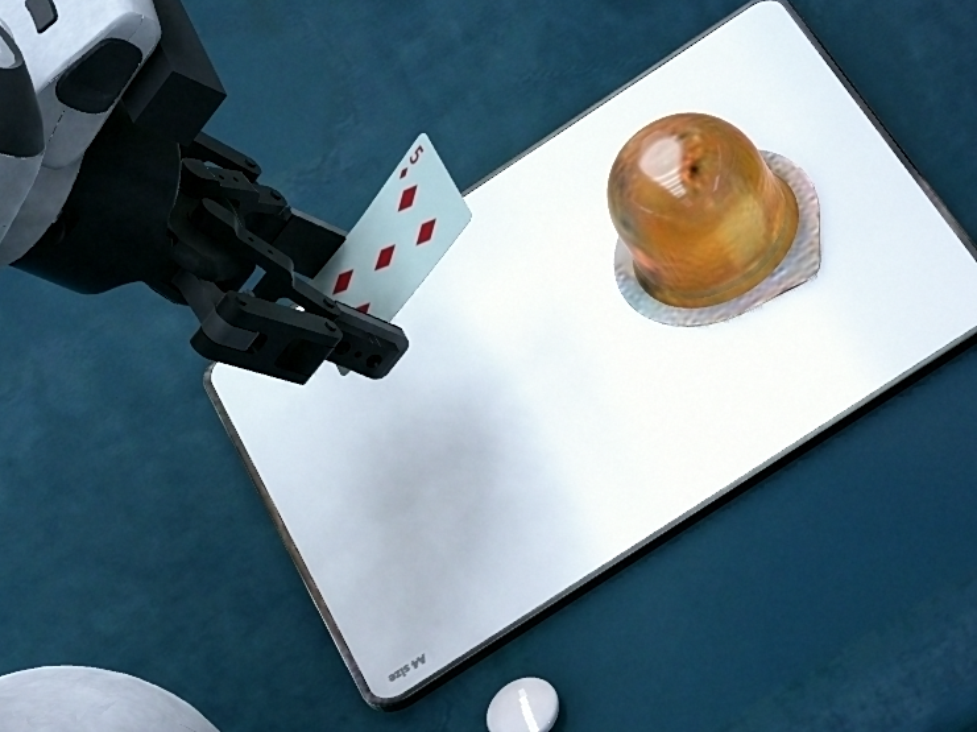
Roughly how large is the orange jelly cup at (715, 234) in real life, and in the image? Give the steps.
True size: about 8.2 cm
Edges: (704, 113), (724, 320)
Apparent size = sqrt((724 - 704)^2 + (320 - 113)^2) = 208 px
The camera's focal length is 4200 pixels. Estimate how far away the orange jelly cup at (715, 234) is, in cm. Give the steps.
Depth = focal length * true size / apparent size = 4200 * 8.2 / 208 = 165.6 cm
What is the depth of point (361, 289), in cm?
163.5
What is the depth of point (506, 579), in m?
1.643
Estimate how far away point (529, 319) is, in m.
1.720
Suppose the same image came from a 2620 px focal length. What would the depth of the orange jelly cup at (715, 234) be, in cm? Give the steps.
Depth = focal length * true size / apparent size = 2620 * 8.2 / 208 = 103.3 cm
